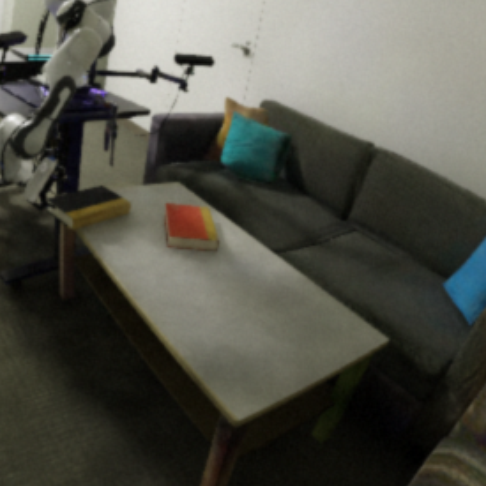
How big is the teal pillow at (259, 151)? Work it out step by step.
Real size: about 30.3 cm
Endpoints: (226, 140), (285, 160)
Size in the image = sqrt((285 - 226)^2 + (160 - 140)^2) = 62 px
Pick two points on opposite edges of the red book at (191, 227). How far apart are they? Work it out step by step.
Real size: about 16.7 cm
Endpoints: (164, 225), (215, 229)
Size in the image = sqrt((215 - 164)^2 + (229 - 225)^2) = 51 px
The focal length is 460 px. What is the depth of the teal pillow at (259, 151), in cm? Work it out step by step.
Distance = focal length * real size / size in the image = 460 * 30.3 / 62 = 224.8 cm
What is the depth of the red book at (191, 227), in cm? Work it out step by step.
Distance = focal length * real size / size in the image = 460 * 16.7 / 51 = 150.6 cm
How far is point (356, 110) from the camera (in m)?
2.167
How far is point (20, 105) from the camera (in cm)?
154.0
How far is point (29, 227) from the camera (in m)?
2.219
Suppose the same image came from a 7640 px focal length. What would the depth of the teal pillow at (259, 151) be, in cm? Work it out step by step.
Distance = focal length * real size / size in the image = 7640 * 30.3 / 62 = 3733.7 cm
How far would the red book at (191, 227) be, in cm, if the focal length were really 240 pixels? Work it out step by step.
Distance = focal length * real size / size in the image = 240 * 16.7 / 51 = 78.6 cm
